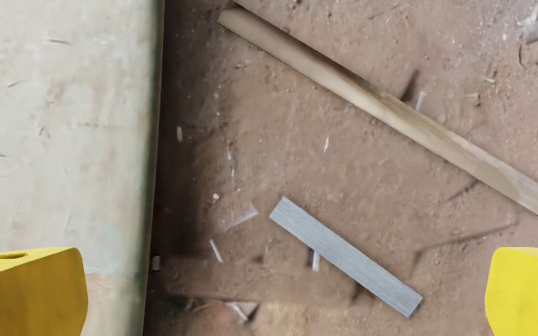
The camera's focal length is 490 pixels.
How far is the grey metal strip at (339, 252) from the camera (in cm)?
43.1
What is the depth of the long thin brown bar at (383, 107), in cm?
43.6
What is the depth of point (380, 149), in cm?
43.2
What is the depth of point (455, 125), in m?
0.428
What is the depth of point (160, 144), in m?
0.437
